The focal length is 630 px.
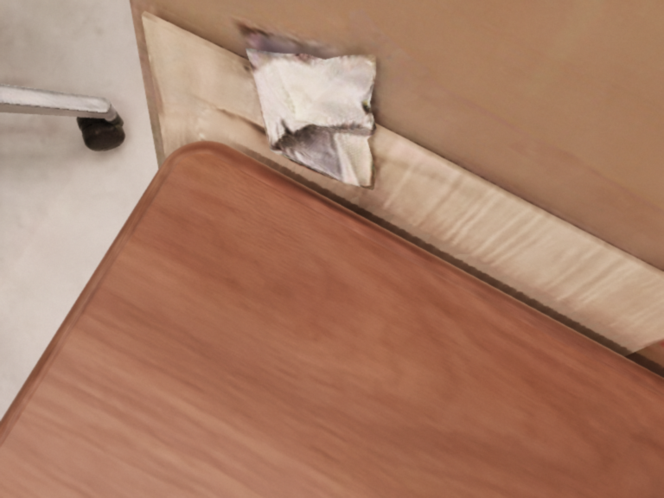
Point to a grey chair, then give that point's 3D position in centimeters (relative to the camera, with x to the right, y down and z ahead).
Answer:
(105, 132), at (-34.2, -17.6, 95.6)

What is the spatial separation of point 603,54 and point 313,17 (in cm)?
8.3

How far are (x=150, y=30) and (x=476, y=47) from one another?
11.7 cm

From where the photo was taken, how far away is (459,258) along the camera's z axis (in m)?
0.25

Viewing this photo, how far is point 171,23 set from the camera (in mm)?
216

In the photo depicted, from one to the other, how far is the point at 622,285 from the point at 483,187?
61 mm

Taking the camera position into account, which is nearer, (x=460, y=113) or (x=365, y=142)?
(x=460, y=113)

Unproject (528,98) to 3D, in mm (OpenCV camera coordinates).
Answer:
(54, -42, 175)

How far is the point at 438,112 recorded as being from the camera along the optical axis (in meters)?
0.20

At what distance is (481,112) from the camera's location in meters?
0.19

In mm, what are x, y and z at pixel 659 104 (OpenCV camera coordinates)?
(81, -36, 156)

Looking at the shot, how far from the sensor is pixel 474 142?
0.20 meters

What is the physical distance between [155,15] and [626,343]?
21.5 centimetres

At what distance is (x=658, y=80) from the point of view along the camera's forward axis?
0.15 m

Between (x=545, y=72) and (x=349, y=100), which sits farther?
(x=349, y=100)

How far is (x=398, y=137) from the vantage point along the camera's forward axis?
0.21 meters

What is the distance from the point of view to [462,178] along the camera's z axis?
20.9 cm

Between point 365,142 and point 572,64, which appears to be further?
point 365,142

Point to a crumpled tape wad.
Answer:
(335,101)
